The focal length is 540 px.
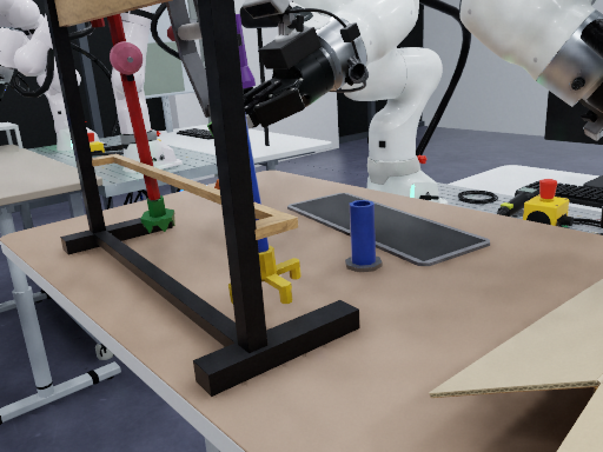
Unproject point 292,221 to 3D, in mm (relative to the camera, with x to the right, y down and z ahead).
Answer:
(-8, -4, 478)

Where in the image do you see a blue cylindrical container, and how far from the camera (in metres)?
(364,246), 0.687 metres

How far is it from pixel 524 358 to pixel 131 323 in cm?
41.1

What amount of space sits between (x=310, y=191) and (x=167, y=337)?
0.57 m

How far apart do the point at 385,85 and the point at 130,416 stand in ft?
4.70

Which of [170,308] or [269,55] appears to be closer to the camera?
[170,308]

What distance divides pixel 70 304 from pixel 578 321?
56.2 centimetres

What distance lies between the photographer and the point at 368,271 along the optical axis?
689mm

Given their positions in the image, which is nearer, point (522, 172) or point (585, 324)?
point (585, 324)

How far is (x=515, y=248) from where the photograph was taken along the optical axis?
73.1 cm

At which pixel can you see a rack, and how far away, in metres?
(223, 62), 0.405 metres

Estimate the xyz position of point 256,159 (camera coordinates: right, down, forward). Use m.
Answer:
(-0.194, -0.284, 2.320)

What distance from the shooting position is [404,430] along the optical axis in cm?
40.9

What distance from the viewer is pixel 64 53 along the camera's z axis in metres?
0.76

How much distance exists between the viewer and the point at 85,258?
806mm

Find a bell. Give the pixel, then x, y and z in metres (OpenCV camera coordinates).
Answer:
(131, 54), at (-0.216, -0.217, 0.688)

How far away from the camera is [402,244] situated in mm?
760

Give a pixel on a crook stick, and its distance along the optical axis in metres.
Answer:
(133, 104), 0.733 metres

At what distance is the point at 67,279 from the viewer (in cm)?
73.2

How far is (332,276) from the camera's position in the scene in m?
0.69

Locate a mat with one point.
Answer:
(402,226)
